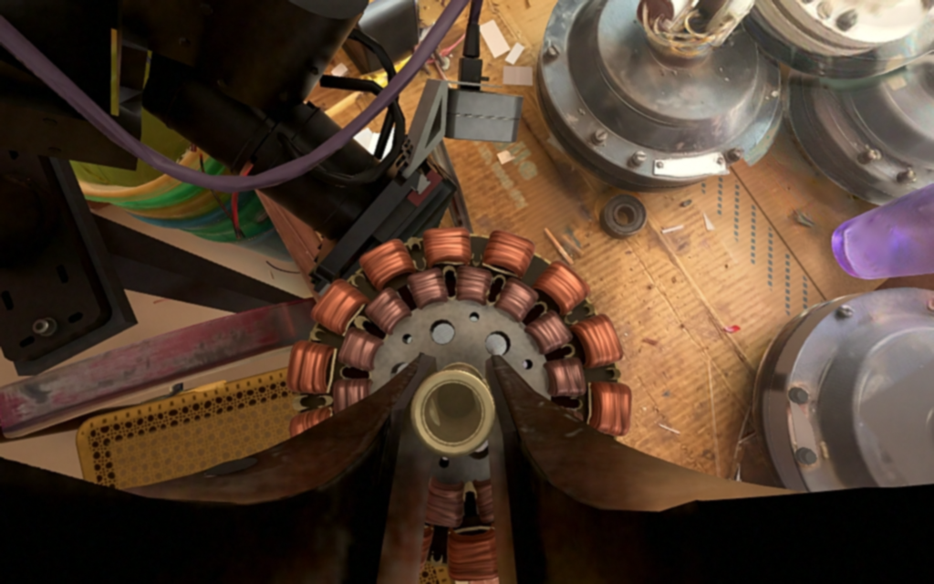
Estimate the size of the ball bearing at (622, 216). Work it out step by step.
Real size ≈ 3.7 cm
Edge pixels: (606, 233), (639, 200)
Size in pixels = √((639 - 606)² + (233 - 200)²) = 47 px
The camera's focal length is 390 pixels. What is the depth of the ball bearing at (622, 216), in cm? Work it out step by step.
Depth = focal length · real size / size in pixels = 390 · 3.7 / 47 = 30.7 cm
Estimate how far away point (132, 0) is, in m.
0.13
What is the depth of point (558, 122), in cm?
29.2
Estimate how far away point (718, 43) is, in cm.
25.6
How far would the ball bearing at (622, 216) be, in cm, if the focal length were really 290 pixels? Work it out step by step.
Depth = focal length · real size / size in pixels = 290 · 3.7 / 47 = 22.8 cm
